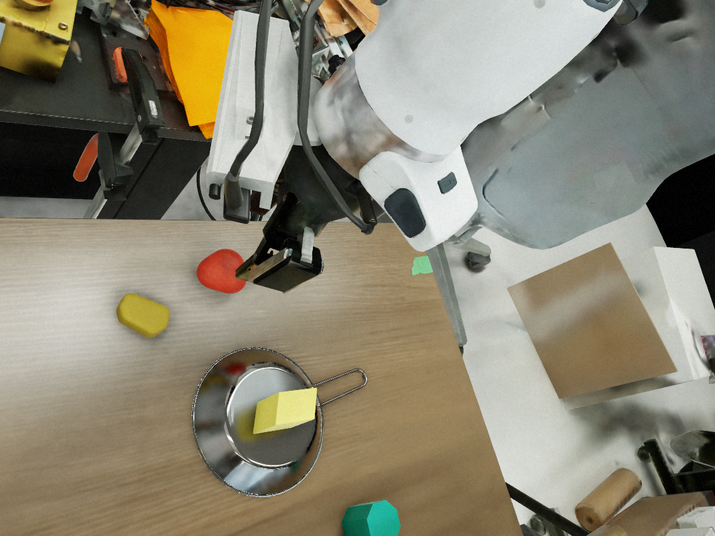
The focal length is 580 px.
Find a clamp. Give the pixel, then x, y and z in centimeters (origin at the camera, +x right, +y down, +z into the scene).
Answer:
(111,150), at (-25.7, -12.3, 60.3)

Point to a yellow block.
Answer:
(265, 421)

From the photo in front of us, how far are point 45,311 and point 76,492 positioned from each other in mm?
143

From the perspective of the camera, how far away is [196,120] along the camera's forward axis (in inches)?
23.81

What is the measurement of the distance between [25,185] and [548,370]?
168.2cm

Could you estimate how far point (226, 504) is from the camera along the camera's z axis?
0.489 metres

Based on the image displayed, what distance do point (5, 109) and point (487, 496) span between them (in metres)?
0.633

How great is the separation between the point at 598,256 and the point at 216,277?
61.32 inches

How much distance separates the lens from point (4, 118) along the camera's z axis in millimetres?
510

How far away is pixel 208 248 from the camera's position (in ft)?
1.895

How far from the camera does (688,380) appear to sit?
5.634 feet

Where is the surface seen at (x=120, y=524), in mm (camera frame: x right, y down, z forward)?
(-179, 194, 436)

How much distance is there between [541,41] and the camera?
0.899 feet

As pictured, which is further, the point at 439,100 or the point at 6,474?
the point at 6,474

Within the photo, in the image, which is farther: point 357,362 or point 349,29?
point 349,29

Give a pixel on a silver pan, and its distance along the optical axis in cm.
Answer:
[277,470], 50.7 cm

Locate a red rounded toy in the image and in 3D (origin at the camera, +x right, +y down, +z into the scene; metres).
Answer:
(224, 271), at (-0.123, 0.003, 0.535)

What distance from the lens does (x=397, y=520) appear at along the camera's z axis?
0.537 meters

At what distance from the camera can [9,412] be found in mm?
421

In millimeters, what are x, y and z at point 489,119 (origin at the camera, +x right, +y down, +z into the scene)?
(246, -277, 1087)

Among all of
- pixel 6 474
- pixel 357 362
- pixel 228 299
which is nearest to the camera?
pixel 6 474
